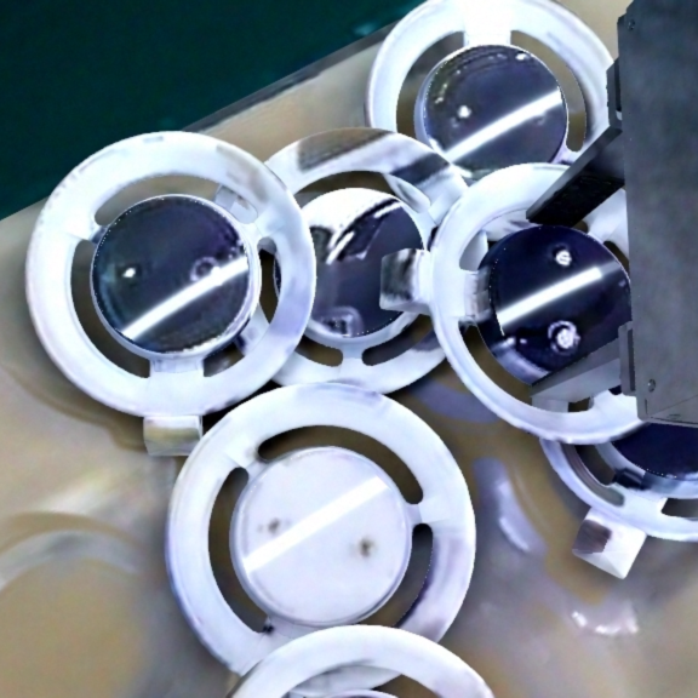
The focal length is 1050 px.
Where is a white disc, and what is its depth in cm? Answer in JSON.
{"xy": [298, 508], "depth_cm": 46.3}
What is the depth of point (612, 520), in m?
0.455
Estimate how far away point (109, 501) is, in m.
0.494
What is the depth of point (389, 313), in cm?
50.3
